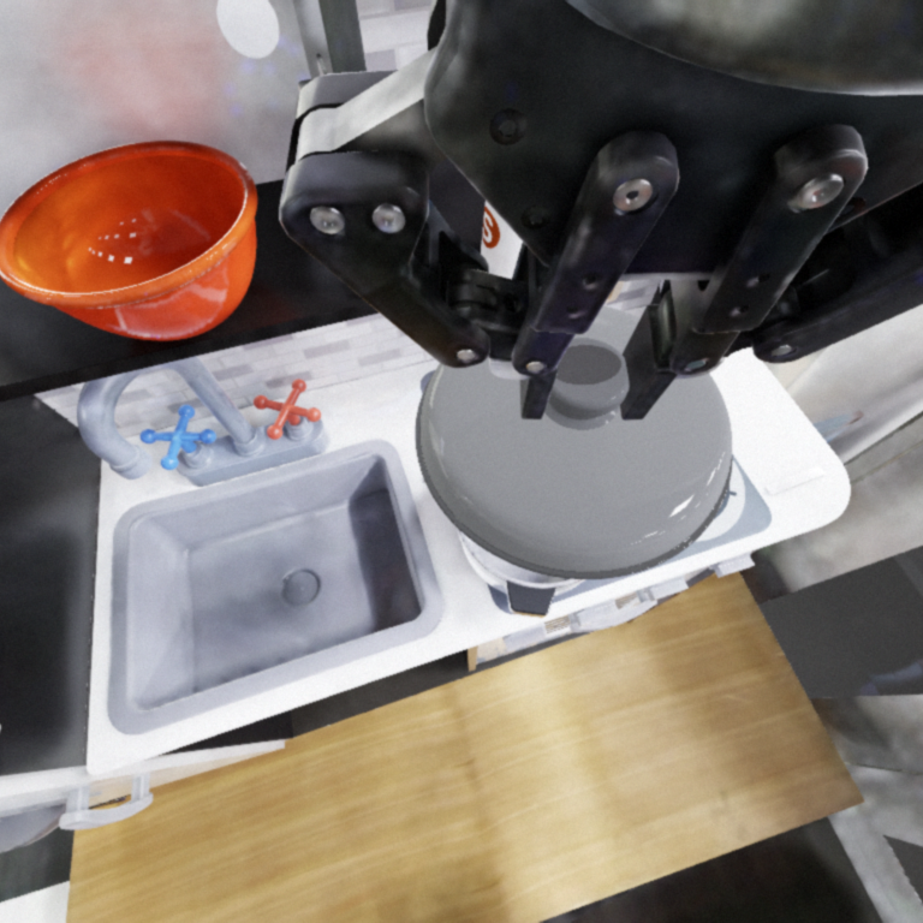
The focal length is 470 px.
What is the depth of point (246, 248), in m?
0.217
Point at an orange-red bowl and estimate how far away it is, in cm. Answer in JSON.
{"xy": [123, 272], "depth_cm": 25.1}
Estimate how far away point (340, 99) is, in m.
0.077
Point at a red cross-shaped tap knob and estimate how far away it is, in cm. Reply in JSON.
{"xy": [314, 415], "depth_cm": 39.6}
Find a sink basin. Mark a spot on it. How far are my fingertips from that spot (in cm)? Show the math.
Where the fingertips would meet: at (580, 393), depth ≈ 16.8 cm
Sink basin: at (182, 612), depth ≈ 44.0 cm
Ahead = object depth − fingertip depth = 44.0 − 16.8 = 27.2 cm
Right of the fingertips ≈ -30.5 cm
Down from the fingertips ≈ 16.4 cm
Distance = √(ahead² + right² + down²) = √(27.2² + (-30.5)² + 16.4²) = 44.0 cm
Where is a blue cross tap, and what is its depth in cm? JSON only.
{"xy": [186, 442], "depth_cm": 39.6}
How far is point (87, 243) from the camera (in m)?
0.239
